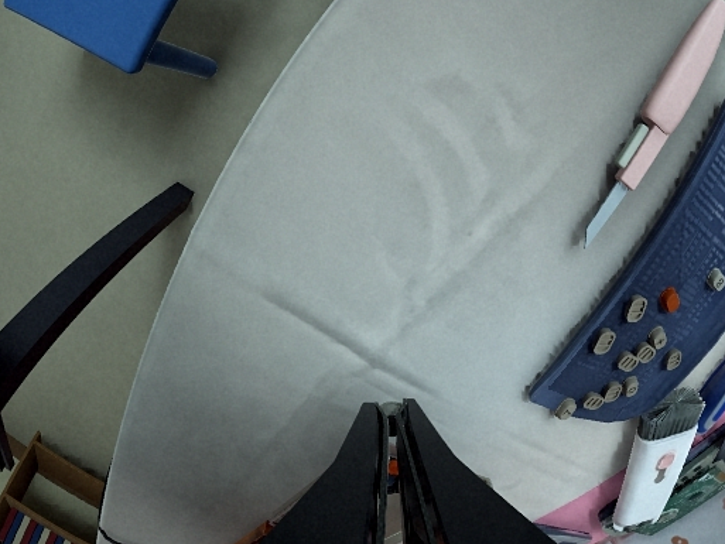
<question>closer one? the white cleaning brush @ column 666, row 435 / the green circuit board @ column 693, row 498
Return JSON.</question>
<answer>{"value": "white cleaning brush"}</answer>
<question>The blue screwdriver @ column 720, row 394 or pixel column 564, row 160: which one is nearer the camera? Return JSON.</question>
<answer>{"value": "pixel column 564, row 160"}</answer>
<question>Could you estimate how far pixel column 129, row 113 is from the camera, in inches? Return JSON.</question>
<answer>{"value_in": 24.3}</answer>
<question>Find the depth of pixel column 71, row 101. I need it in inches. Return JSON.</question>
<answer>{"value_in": 23.4}</answer>
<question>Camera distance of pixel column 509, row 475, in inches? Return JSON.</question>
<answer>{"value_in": 7.6}</answer>
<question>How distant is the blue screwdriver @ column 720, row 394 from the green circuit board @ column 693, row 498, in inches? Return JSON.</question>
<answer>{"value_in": 5.6}</answer>
